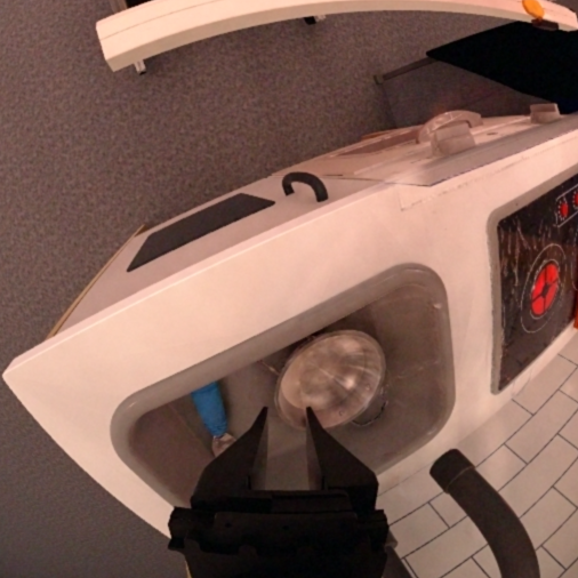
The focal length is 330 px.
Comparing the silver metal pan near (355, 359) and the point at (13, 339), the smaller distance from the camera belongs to the silver metal pan near (355, 359).
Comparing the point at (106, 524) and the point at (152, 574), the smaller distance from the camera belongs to the point at (106, 524).
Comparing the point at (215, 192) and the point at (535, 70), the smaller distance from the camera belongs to the point at (535, 70).
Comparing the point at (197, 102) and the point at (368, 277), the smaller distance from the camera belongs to the point at (368, 277).
